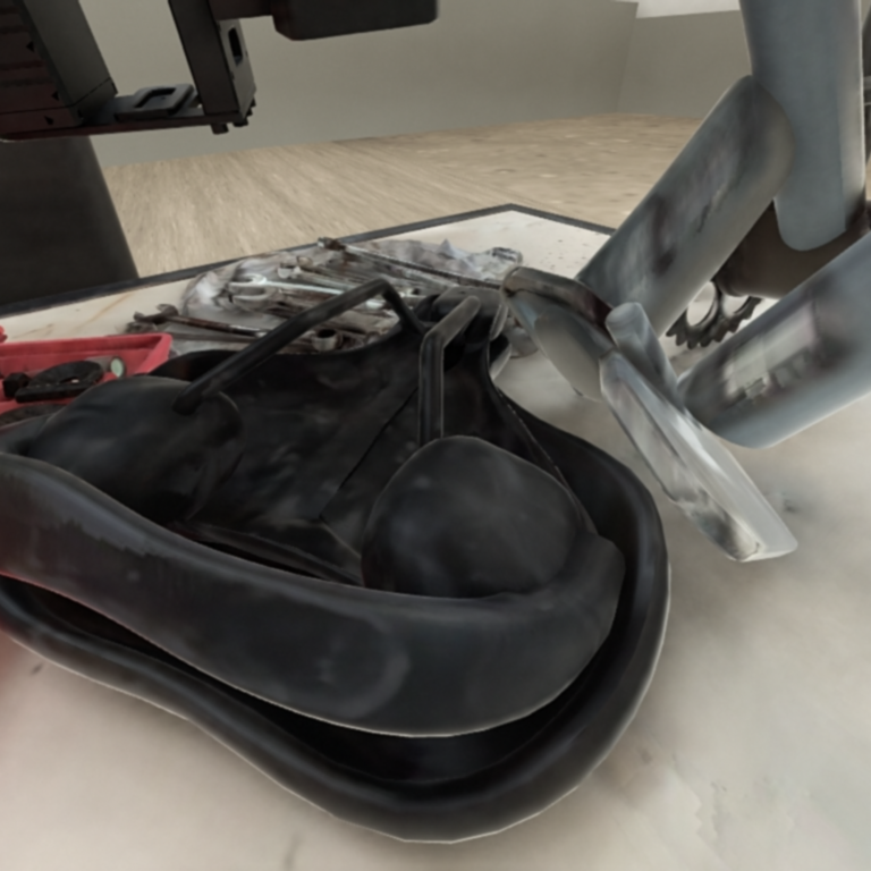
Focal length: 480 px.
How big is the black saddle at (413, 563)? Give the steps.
Actual size ≈ 14.2 cm
Edges: (99, 683), (638, 478)
Size in the image = sqrt((638 - 99)^2 + (683 - 478)^2) = 577 px
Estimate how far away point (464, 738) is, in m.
0.112
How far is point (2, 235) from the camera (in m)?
0.398
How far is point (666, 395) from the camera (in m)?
0.157
